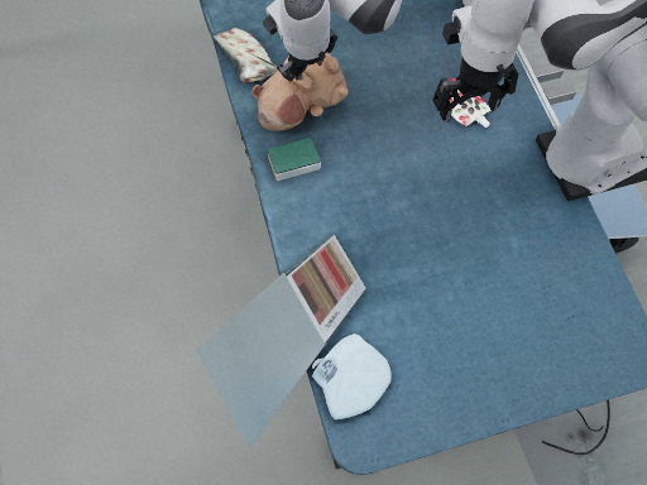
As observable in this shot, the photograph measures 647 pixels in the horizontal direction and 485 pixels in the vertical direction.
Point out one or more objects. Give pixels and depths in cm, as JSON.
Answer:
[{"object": "striped red-brown box", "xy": [302, 318], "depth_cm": 153.9}, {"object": "cream wrapped packet", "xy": [243, 42], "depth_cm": 186.7}]

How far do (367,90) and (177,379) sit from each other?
101.7 centimetres

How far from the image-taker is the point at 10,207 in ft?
8.220

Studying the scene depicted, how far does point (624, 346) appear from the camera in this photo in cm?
155.4

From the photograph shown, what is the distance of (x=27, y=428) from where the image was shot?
2182mm

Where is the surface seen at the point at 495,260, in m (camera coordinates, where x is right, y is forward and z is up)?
(0.363, 1.635, -0.039)

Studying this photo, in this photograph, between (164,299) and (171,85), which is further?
(171,85)

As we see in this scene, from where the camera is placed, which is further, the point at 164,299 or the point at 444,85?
the point at 164,299

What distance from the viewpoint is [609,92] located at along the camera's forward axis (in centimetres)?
151.3

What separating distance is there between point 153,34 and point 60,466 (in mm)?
1559

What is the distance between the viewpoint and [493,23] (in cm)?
116.5

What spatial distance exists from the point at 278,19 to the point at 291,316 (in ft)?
1.864

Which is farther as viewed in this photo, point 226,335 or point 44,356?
point 44,356

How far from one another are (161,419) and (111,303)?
39.9 cm

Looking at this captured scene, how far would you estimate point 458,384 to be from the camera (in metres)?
1.509

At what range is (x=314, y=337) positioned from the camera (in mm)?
1522

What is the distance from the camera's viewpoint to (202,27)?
287.8 centimetres

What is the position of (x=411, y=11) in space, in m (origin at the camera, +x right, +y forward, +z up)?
(0.220, 1.950, 0.579)
